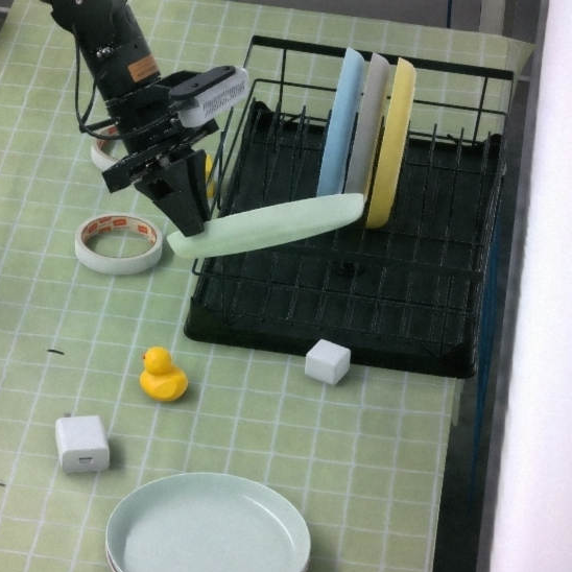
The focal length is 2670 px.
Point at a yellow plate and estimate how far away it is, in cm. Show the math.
Position in the image: (387, 170)
Edge pixels: (377, 227), (409, 62)
Size in pixels = √((409 - 377)² + (227 - 62)²) = 168 px
True size ≈ 17.5 cm
Distance = focal length × true size / size in pixels = 2670 × 17.5 / 168 = 278.1 cm
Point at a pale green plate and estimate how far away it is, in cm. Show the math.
Position in the image: (173, 533)
Edge pixels: (105, 537), (310, 537)
Size in pixels = 310 - 105 = 205 px
True size ≈ 18.5 cm
Distance = focal length × true size / size in pixels = 2670 × 18.5 / 205 = 241.0 cm
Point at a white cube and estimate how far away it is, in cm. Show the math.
Position in the image: (78, 452)
Edge pixels: (57, 443), (107, 440)
Size in pixels = √((107 - 57)² + (443 - 440)²) = 50 px
True size ≈ 4.7 cm
Distance = focal length × true size / size in pixels = 2670 × 4.7 / 50 = 251.0 cm
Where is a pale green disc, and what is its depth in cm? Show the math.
Position in the image: (264, 228)
Edge pixels: (171, 248), (362, 205)
Size in pixels = √((362 - 171)² + (248 - 205)²) = 196 px
True size ≈ 17.7 cm
Distance = focal length × true size / size in pixels = 2670 × 17.7 / 196 = 241.1 cm
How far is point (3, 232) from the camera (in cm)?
284.3
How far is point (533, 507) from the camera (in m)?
1.441
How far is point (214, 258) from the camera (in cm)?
279.6
